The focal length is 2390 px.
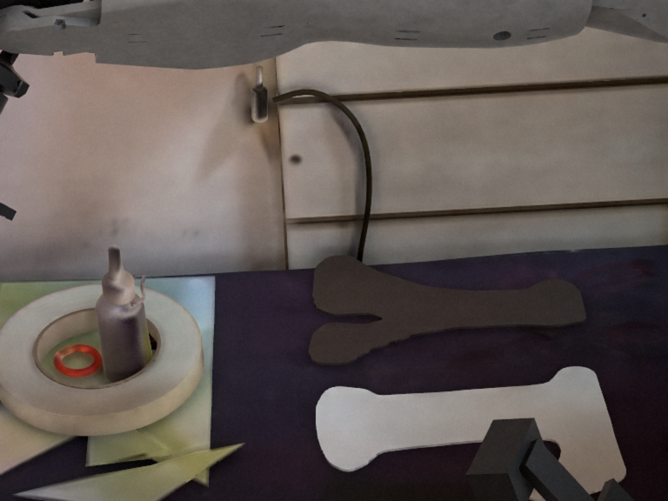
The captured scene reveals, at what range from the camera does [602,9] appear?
1346mm

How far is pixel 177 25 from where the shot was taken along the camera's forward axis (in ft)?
4.26

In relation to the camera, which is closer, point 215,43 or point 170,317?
point 215,43

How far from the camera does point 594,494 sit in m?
1.49

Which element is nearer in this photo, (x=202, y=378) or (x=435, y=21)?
(x=435, y=21)

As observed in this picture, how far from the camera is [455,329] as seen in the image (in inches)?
63.76

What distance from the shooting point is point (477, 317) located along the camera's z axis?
64.01 inches

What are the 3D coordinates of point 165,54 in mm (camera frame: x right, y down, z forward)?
(-93, -109, 1326)

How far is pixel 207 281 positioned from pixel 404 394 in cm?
18.3

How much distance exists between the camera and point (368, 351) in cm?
160.3

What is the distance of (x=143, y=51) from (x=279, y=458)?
0.32 m

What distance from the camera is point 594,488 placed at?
1.49m

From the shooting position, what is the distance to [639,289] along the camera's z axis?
5.411ft

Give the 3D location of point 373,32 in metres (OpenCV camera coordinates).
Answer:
(0.022, -0.121, 1.327)

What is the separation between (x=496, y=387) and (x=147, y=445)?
0.762 feet

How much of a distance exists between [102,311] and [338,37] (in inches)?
11.89
